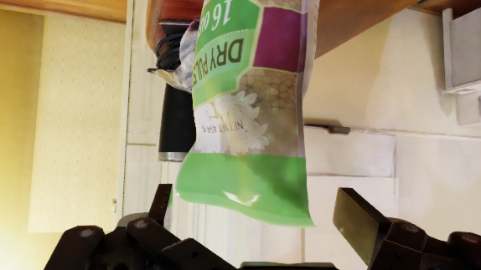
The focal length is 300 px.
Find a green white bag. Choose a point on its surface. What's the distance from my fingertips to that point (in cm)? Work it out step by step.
Where the fingertips would meet: pixel (250, 191), depth ~ 17.3 cm
Green white bag: pixel (260, 175), depth ~ 15.5 cm
Forward = object depth - fingertip depth = 15.5 - 17.3 = -1.8 cm
Right of the fingertips ~ 0.2 cm
Down from the fingertips ~ -1.1 cm
Straight-line distance = sqrt(forward**2 + right**2 + down**2) = sqrt((-1.8)**2 + 0.2**2 + (-1.1)**2) = 2.1 cm
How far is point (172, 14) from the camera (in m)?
0.371
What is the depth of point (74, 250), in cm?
9.6
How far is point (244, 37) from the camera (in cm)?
15.7
